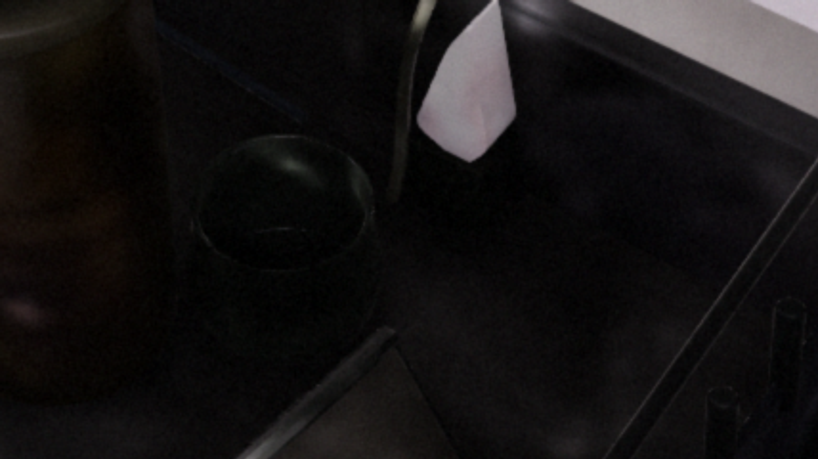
[request] will need to grip the dark round container at (262, 201), how wide is it
[reply] 7.6 cm
[request] How far does the camera sit from the dark round container at (262, 201)?
[reply] 81.8 cm
